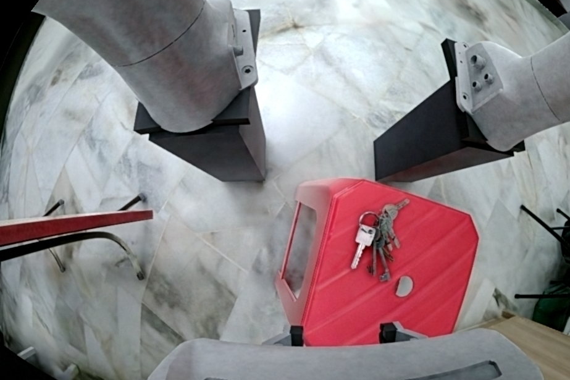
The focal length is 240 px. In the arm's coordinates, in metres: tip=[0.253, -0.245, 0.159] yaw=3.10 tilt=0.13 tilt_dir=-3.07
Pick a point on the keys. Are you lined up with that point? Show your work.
Keys: pixel (364, 236)
Spot straight below the gripper: (317, 283)
Error right in the picture ~ 0.061 m
Error up in the picture ~ 0.064 m
Picture right, in the arm's axes = (cos(yaw), sin(yaw)) = (cos(3.10), sin(3.10)) = (-0.999, 0.042)
Picture up, in the arm's axes = (-sin(yaw), cos(yaw)) = (-0.042, -0.999)
Move = error right * picture right + error up * picture up = 0.061 * (-0.999, 0.042) + 0.064 * (-0.042, -0.999) = (-0.064, -0.061) m
New position = tip + move = (0.253, -0.245) + (-0.064, -0.061) = (0.189, -0.306) m
Distance to move = sqrt((-0.064)**2 + (-0.061)**2) = 0.088 m
Lined up (within 0.02 m)? 0.088 >= 0.02, so no
